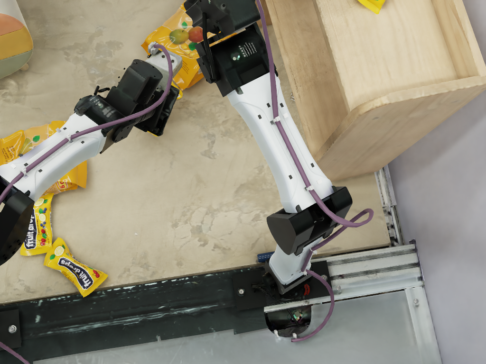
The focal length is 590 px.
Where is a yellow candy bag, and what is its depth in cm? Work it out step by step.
Position in the image: (57, 257)
Edge pixels: (50, 250), (97, 287)
Span in the image = sqrt((97 - 50)**2 + (287 - 250)**2) = 60 px
Actual span ~ 11.8 cm
Distance = focal length * actual span / span in the image = 590 * 11.8 / 60 = 116.0 cm
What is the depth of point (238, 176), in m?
1.251
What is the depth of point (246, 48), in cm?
74.8
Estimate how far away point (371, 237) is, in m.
1.256
